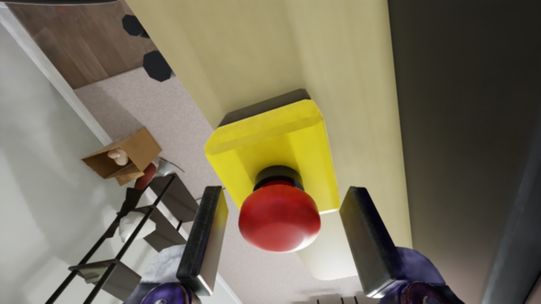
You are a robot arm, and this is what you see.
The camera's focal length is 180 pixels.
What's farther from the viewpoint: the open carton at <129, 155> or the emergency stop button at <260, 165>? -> Farther: the open carton
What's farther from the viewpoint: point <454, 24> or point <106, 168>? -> Farther: point <106, 168>
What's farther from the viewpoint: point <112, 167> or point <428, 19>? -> Farther: point <112, 167>
